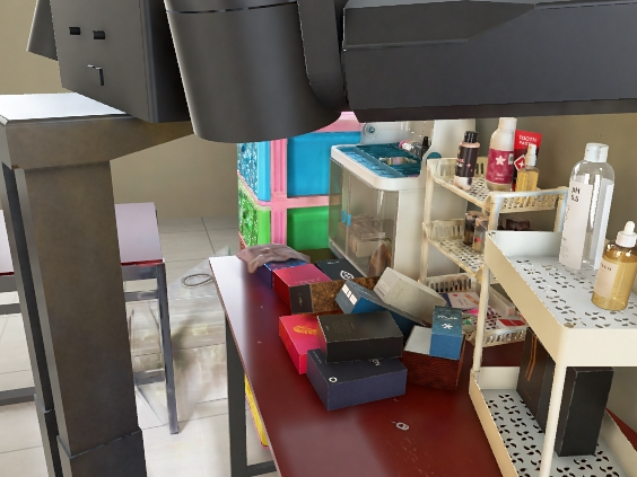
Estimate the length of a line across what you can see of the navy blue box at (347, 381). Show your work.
True size ~ 17.9 cm
Endpoints: (308, 377), (405, 388)
Size in the image = sqrt((405 - 308)**2 + (388 - 377)**2) = 98 px
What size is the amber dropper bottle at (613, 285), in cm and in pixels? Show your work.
True size ~ 9.5 cm
Endpoints: (607, 309), (624, 245)
Size in the image = sqrt((624 - 607)**2 + (309 - 245)**2) = 66 px
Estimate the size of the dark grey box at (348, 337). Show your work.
True size ~ 16.0 cm
Endpoints: (317, 339), (401, 334)
Size in the image = sqrt((401 - 317)**2 + (339 - 334)**2) = 84 px
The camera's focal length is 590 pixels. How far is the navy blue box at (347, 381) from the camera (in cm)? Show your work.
Distance = focal length * true size / size in the image = 590 * 17.9 / 98 = 107.8 cm
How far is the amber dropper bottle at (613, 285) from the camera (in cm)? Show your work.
Distance = focal length * true size / size in the image = 590 * 9.5 / 66 = 84.9 cm
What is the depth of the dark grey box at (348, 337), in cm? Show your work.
Distance = focal length * true size / size in the image = 590 * 16.0 / 84 = 112.4 cm
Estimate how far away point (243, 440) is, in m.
1.83
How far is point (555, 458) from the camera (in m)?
0.94
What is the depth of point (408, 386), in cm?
111.0
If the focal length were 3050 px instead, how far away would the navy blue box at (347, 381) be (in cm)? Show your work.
Distance = focal length * true size / size in the image = 3050 * 17.9 / 98 = 557.1 cm
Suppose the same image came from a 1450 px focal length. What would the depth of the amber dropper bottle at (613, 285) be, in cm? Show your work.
Distance = focal length * true size / size in the image = 1450 * 9.5 / 66 = 208.7 cm
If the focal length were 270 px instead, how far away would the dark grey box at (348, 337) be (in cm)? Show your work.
Distance = focal length * true size / size in the image = 270 * 16.0 / 84 = 51.4 cm
